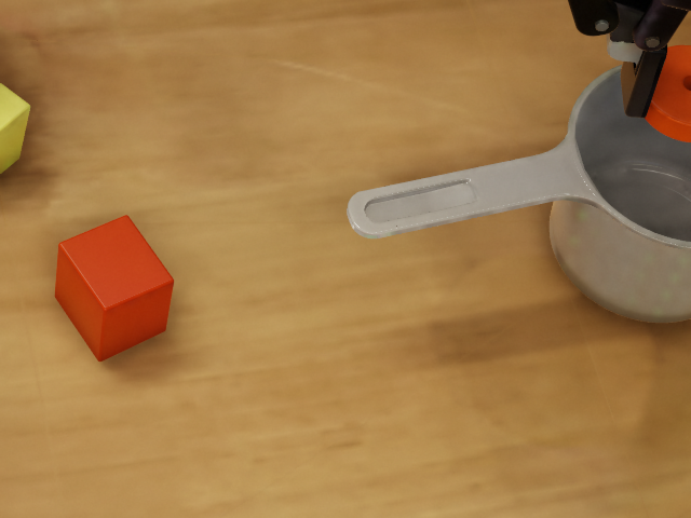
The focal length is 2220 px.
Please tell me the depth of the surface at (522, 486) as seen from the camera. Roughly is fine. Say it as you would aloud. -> Seventy-eight centimetres.
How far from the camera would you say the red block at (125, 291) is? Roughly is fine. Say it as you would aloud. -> Seventy-six centimetres.
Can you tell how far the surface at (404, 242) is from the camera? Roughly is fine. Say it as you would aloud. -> Eighty-three centimetres.
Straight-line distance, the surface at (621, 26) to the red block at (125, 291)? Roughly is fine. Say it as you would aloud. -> Nineteen centimetres.
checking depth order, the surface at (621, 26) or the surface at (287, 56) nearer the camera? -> The surface at (621, 26).
